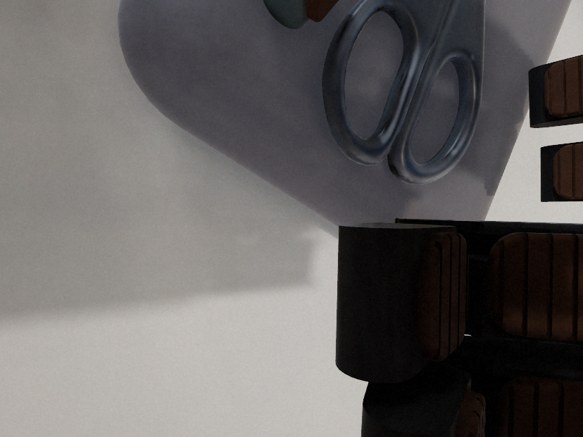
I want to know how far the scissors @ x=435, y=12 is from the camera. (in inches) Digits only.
4.1
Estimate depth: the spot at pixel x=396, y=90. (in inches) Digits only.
4.2
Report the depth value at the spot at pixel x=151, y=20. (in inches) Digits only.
3.5
